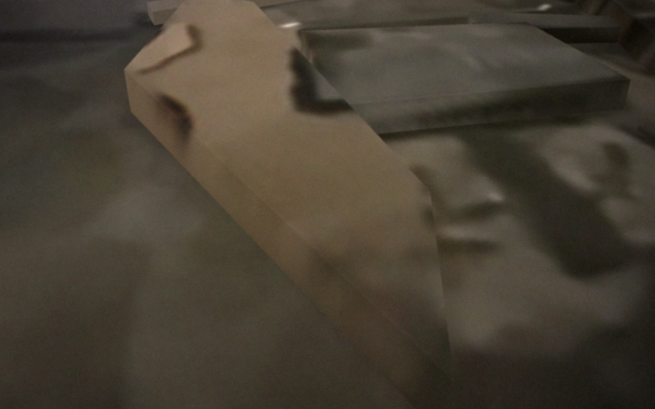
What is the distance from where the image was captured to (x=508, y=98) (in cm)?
43.1

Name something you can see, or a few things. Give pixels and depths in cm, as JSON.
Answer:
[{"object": "grey rectangular slab", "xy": [454, 61], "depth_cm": 46.2}, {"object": "brown cardboard scrap", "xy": [379, 213], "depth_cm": 29.4}]

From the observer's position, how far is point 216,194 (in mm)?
352

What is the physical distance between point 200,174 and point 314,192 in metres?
0.084

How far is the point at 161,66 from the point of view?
42.9 centimetres

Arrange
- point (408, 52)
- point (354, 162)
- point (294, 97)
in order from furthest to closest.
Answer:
point (408, 52)
point (294, 97)
point (354, 162)

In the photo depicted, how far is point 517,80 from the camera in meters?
0.440

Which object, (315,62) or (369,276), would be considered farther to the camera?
(315,62)

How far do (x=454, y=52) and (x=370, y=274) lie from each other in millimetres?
265

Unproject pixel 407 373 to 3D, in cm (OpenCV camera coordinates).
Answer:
(2.9, 6.1, 24.1)

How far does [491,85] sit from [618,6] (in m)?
0.217

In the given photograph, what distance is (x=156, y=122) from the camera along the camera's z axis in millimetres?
402

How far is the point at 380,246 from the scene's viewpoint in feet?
0.901

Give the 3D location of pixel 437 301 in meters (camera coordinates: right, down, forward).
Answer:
(0.041, 0.036, 0.247)

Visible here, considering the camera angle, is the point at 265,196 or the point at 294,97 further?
the point at 294,97

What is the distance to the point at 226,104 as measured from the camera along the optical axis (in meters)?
0.384

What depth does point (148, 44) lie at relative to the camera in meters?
0.461

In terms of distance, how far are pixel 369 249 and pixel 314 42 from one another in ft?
0.831
